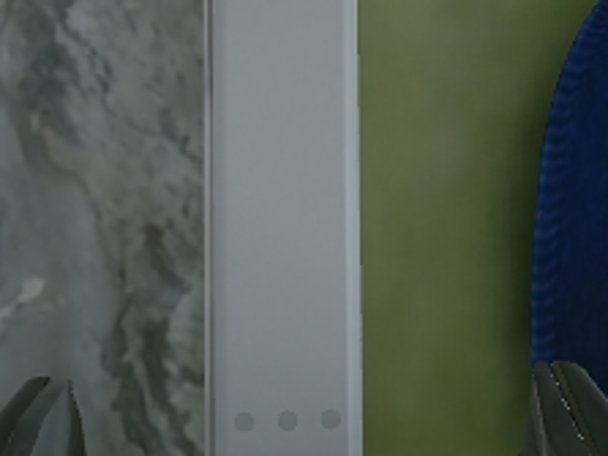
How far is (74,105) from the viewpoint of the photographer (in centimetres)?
17.0

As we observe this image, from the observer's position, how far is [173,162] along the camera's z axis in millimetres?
172

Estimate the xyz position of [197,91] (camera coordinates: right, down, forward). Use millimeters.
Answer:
(-16, -20, 173)

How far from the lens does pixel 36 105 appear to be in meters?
0.17

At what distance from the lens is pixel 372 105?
173 mm

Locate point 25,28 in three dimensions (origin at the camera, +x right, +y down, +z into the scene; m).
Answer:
(-0.041, -0.029, 0.170)

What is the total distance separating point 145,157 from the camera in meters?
0.17

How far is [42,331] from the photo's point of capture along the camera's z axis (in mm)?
169

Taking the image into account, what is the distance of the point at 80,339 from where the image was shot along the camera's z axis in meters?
0.17

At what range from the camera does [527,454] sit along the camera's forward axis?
10.6cm

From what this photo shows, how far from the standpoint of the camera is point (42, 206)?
16.9 centimetres

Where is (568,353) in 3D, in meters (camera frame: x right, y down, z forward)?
(0.037, 0.017, 0.162)
